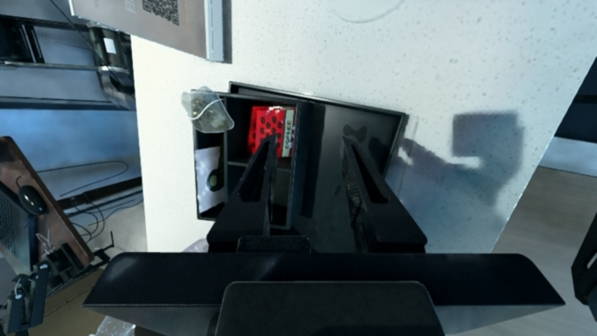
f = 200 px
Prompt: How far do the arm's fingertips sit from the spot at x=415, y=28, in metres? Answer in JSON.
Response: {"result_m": 0.212}

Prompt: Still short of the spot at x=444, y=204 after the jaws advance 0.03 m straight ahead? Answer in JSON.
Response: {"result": true}

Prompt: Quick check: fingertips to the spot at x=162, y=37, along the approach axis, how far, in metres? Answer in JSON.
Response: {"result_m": 0.178}

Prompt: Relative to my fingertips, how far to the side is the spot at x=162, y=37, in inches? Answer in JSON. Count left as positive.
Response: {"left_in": 6.3}

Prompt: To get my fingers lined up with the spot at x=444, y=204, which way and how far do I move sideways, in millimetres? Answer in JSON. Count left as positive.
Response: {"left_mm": -179}

